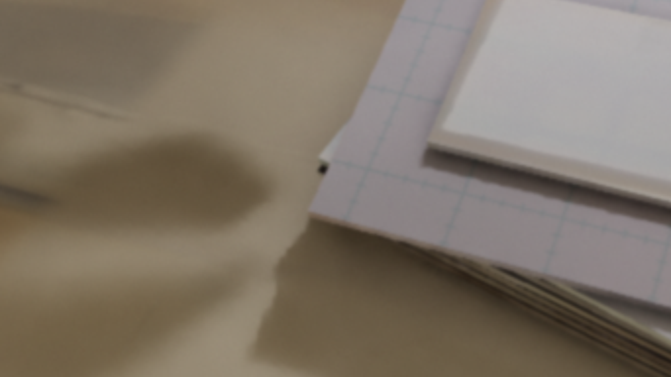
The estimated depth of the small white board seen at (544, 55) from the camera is 676 millimeters.
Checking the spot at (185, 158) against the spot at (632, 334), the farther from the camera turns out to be the spot at (185, 158).
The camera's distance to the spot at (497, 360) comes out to 644 millimeters.
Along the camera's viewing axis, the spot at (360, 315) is 666 millimeters out.
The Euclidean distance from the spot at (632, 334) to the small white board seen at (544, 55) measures 152 millimeters.
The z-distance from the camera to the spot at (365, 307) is 669 millimeters.
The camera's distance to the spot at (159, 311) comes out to 682 millimeters.
